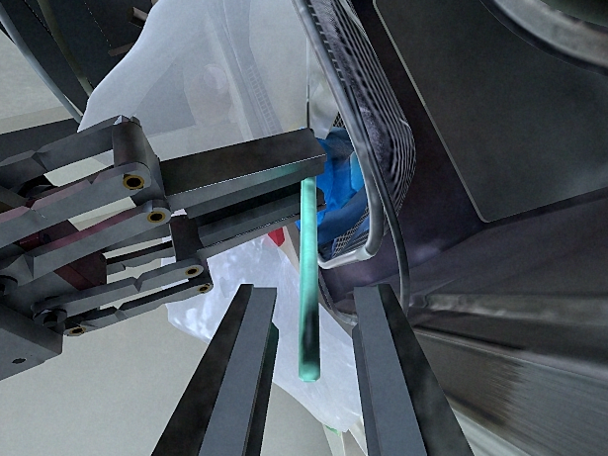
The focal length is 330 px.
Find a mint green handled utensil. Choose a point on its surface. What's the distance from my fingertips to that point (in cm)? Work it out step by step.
Where the fingertips would meet: pixel (315, 314), depth ≈ 10.7 cm
Mint green handled utensil: pixel (313, 374), depth ≈ 9.9 cm
Forward = object depth - fingertip depth = 9.9 - 10.7 = -0.8 cm
Right of the fingertips ≈ 0.0 cm
Down from the fingertips ≈ 1.6 cm
Total distance = √(forward² + right² + down²) = √((-0.8)² + 0.0² + 1.6²) = 1.8 cm
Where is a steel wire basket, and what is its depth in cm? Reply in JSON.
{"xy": [331, 42], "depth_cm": 15.9}
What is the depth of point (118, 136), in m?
0.110
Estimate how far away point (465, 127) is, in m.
0.369
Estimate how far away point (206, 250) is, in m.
0.151
